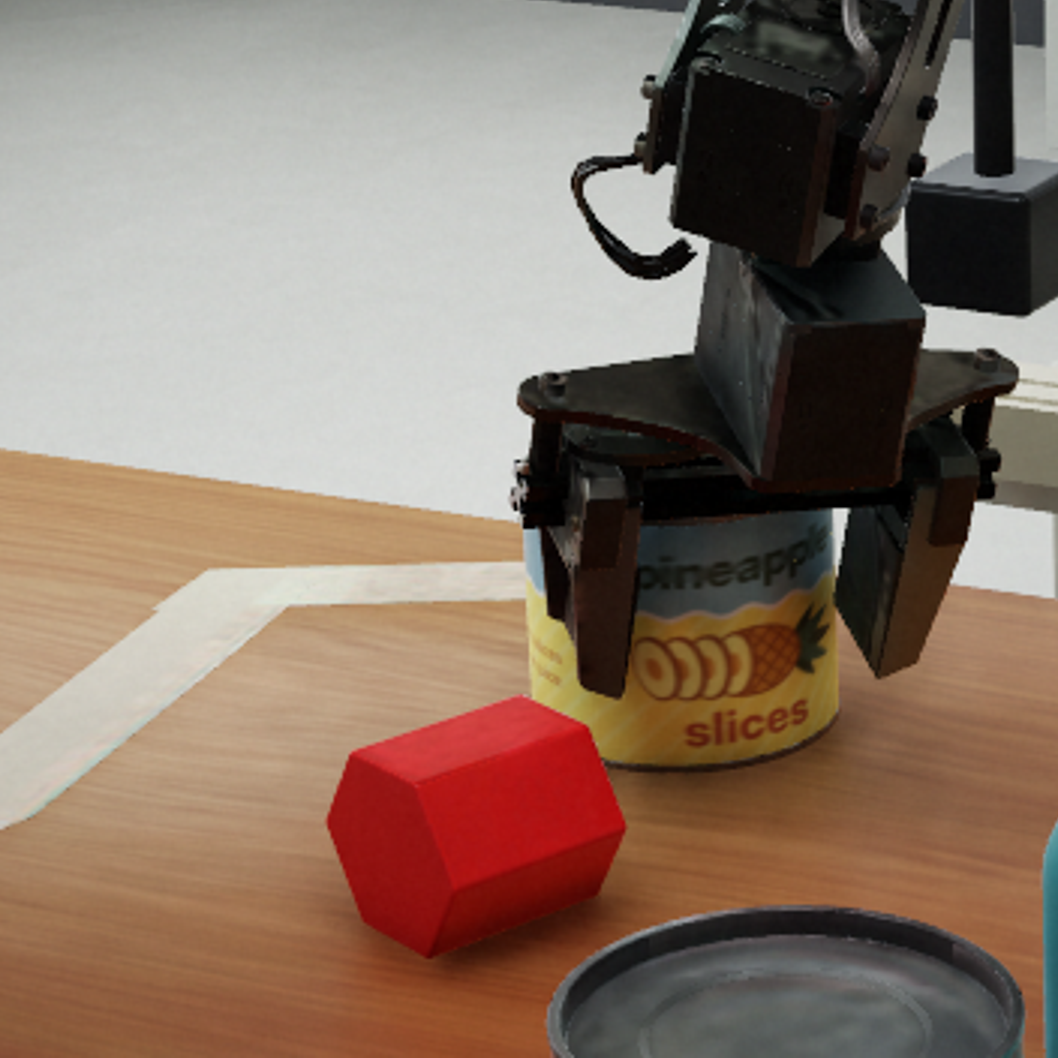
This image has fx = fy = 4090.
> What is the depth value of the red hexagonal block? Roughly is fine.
0.76 m, roughly.
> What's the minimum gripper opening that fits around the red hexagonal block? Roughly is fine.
About 0.05 m across.
